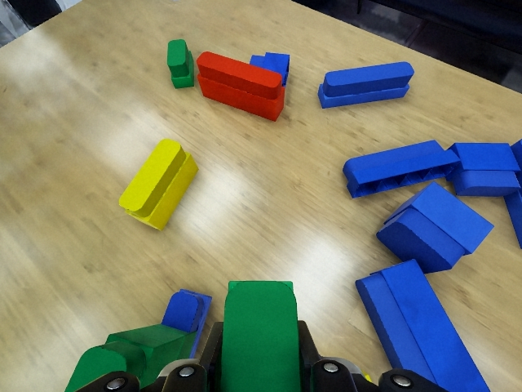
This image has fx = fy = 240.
[request] Measure longest side of the yellow block at (x=148, y=204). In cm, please. Round it. Leave out the unit.
[reply] 9
[request] Width across the long blue block at (x=405, y=166), please. In cm, please. Round it. Leave out the unit.
[reply] 5
[request] What would you say the width of the red block at (x=230, y=82) is, in cm? Round it. Leave out the unit.
[reply] 6
[request] wondering how long the red block at (x=230, y=82) is
In cm, please. Round it. Leave out the unit.
[reply] 13
[request] How long is the long blue block at (x=405, y=166) in actual size, in cm? Round it. Leave out the unit.
[reply] 13
